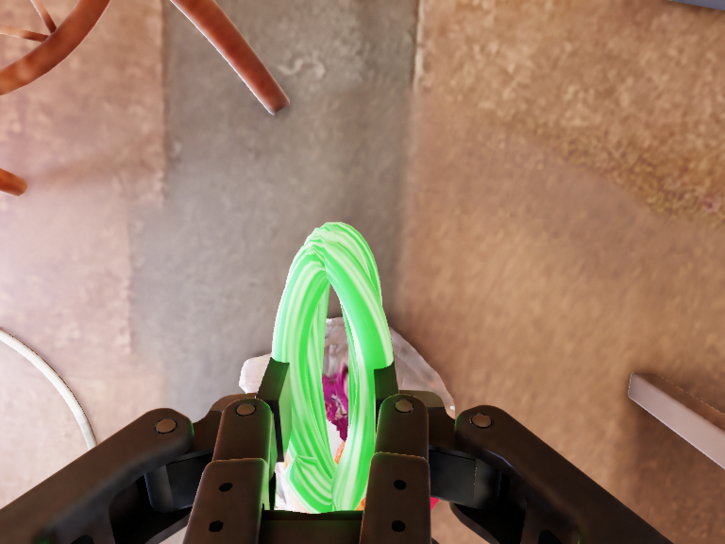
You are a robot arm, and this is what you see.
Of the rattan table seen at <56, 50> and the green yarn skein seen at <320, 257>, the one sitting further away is the rattan table.
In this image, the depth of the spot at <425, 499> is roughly 8.4cm.
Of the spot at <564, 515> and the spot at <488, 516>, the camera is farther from the spot at <488, 516>.
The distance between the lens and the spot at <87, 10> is 27.5cm.
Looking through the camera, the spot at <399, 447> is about 10.2cm away.
